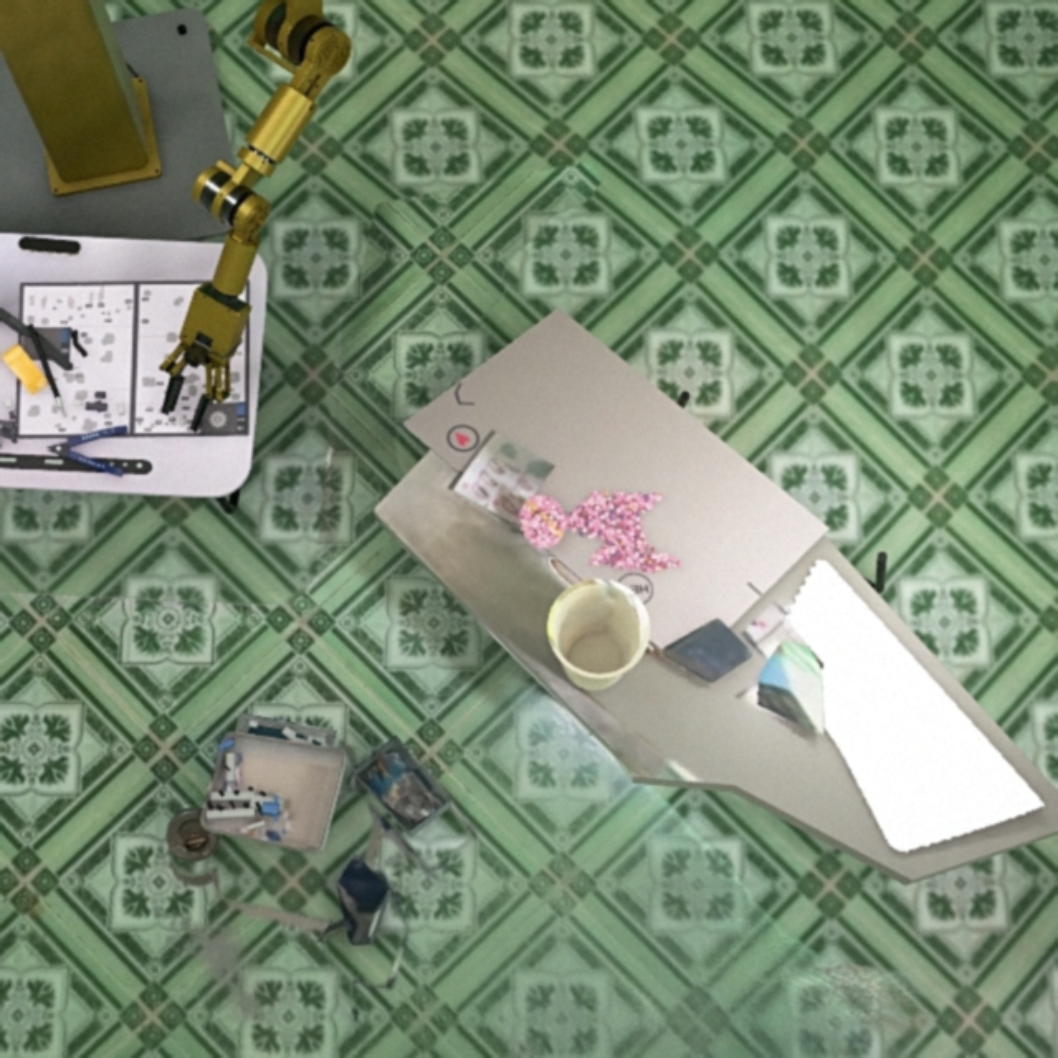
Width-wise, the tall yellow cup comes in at 0.15m.
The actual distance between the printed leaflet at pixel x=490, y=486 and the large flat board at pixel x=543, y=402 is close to 0.17m.
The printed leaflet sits 3.57m from the camera.
